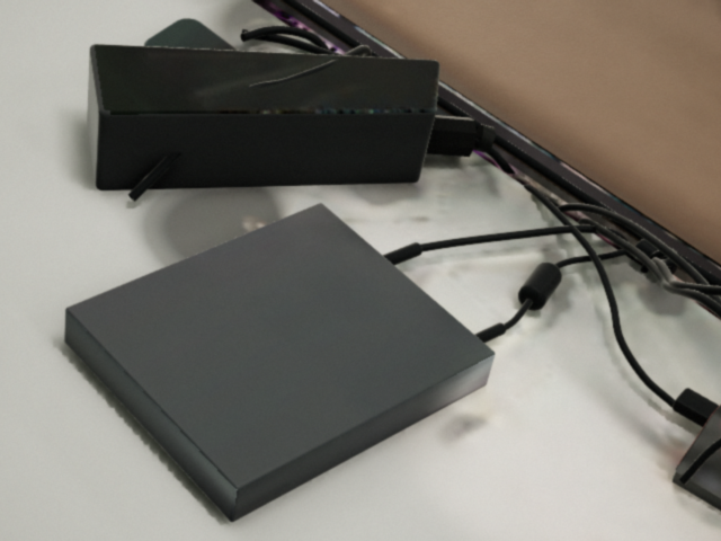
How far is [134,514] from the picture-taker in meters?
0.659

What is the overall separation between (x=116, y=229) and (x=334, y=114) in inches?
5.53

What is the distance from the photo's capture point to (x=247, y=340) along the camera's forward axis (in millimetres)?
724

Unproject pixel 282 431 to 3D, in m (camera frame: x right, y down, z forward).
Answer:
(-0.036, 0.075, 0.680)

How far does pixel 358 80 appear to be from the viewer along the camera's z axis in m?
0.869

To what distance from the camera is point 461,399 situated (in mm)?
750

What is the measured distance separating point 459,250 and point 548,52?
9.51 inches

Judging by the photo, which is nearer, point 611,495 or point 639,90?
point 611,495

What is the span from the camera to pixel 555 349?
0.791 m

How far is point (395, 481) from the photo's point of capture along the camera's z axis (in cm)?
69.9

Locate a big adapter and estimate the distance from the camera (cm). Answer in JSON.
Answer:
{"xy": [336, 108], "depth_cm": 84.2}

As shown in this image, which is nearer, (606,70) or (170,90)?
(170,90)

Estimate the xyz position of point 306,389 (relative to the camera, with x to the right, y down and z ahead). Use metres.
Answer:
(-0.026, 0.057, 0.704)

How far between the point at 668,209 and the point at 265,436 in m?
0.335

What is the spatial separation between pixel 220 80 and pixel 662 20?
1.309 feet

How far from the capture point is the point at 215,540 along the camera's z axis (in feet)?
2.148

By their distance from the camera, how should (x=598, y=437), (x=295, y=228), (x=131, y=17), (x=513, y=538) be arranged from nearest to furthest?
1. (x=513, y=538)
2. (x=598, y=437)
3. (x=295, y=228)
4. (x=131, y=17)

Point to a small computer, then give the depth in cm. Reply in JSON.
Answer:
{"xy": [249, 330], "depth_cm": 73.0}

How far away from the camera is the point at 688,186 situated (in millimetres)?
921
